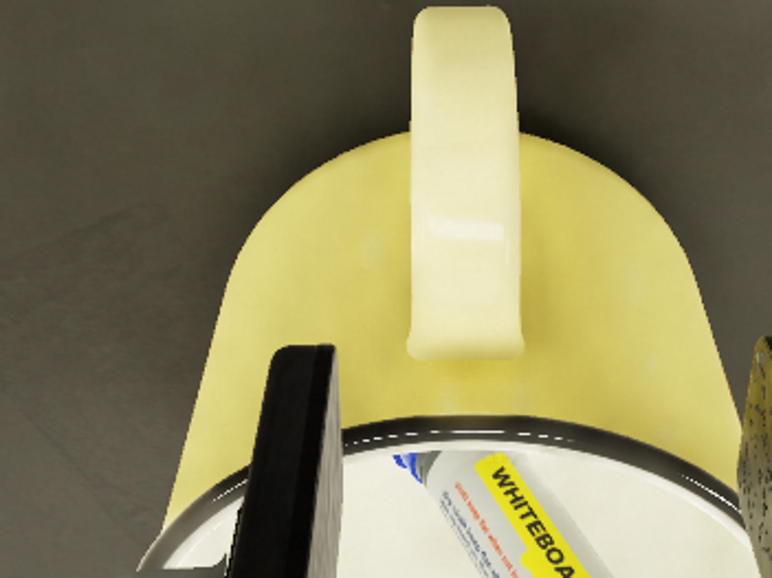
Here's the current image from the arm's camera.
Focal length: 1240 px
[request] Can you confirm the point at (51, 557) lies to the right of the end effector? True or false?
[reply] False.
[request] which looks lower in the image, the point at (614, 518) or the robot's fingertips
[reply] The point at (614, 518) is lower in the image.
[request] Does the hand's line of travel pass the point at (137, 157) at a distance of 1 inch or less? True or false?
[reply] False.
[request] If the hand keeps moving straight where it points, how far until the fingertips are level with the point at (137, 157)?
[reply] Measured along the approach axis, the fingertips are short of the point at (137, 157) by 3.8 inches.
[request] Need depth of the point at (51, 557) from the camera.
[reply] Looking through the camera, the point at (51, 557) is about 11.2 inches away.
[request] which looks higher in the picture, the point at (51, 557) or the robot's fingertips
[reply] The robot's fingertips are higher in the picture.
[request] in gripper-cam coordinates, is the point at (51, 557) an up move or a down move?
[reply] To face the point at (51, 557) head-on, the arm should shift in its camera frame down.
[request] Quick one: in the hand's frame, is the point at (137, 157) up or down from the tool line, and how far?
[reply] In the gripper's frame, the vertical correction needed to align with the point at (137, 157) is 0.9 inches down.
